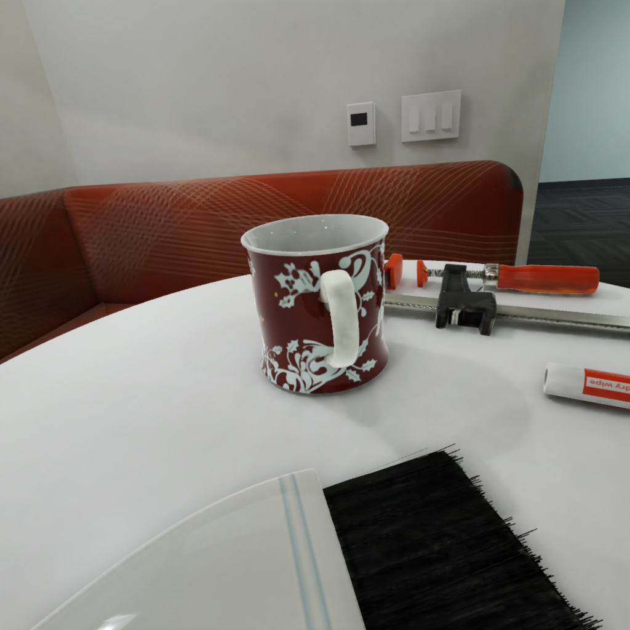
Seen from the camera, the marker near (566, 386) lies at a depth of 21.1 cm.
From the viewpoint, the surface at (509, 282) is farther than the red floral mug near (341, 338) by approximately 17.2 cm.
The straight-line distance between the red floral mug near (341, 338) and the marker near (566, 386) is 13.3 cm.
When the surface at (134, 456) and the surface at (181, 209) are compared by distance to the camera, the closer is the surface at (134, 456).
The Euclidean distance from the surface at (509, 282) to the surface at (392, 247) measures 57.5 cm.
Seen from the camera, the surface at (392, 247) lies further off than the surface at (624, 373) by about 67.2 cm.
The estimated depth of the surface at (223, 372) from the camera is 27.4 cm.
